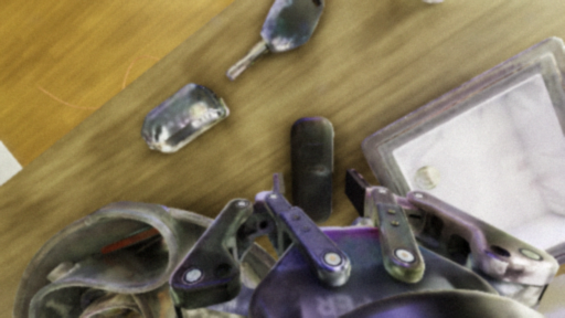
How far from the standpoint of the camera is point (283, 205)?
11.3 cm

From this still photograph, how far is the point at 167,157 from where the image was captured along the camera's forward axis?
0.185 meters

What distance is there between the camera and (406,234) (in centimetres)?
8.2

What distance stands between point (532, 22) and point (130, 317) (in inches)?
16.47

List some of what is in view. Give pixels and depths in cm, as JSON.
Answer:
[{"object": "small shiny oblong block", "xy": [196, 106], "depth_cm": 15.9}, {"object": "small round disc", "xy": [430, 173], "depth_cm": 17.2}, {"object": "small black remote", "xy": [311, 160], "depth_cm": 16.7}]

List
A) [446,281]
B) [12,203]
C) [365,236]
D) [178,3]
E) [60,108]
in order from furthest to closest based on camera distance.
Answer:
[60,108]
[178,3]
[12,203]
[365,236]
[446,281]

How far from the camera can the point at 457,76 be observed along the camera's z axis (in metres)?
0.164

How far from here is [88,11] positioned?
0.867 meters

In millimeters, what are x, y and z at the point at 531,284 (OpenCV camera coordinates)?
(89, 45, 74)

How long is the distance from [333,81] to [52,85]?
134.6 cm

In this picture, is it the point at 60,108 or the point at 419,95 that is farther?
the point at 60,108

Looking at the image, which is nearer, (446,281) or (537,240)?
(446,281)

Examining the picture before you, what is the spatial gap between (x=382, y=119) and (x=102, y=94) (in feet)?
3.932

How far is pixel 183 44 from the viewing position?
0.167m

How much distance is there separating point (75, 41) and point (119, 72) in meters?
0.219

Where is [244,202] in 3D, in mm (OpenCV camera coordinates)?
(-22, 25, 117)

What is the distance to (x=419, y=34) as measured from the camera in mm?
159

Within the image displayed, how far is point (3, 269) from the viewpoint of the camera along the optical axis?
214 millimetres
